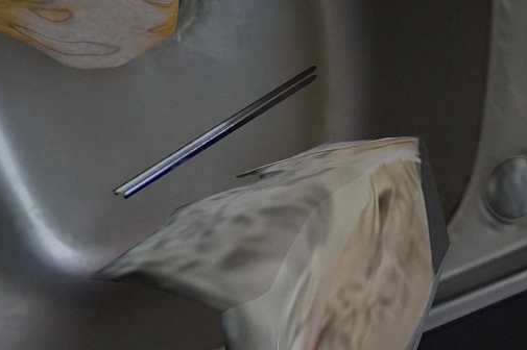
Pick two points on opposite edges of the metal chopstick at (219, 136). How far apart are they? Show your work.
Actual size ~ 20.5 cm
Edges: (124, 196), (317, 75)
Size in the image = sqrt((317 - 124)**2 + (196 - 75)**2) = 228 px
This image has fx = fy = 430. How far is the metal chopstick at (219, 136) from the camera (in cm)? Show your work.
Distance = focal length * actual size / size in the image = 430 * 20.5 / 228 = 38.7 cm
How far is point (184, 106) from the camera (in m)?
0.382
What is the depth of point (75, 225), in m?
0.380
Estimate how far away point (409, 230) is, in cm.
17.2
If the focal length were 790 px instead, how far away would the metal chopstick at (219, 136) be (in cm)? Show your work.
Distance = focal length * actual size / size in the image = 790 * 20.5 / 228 = 71.0 cm
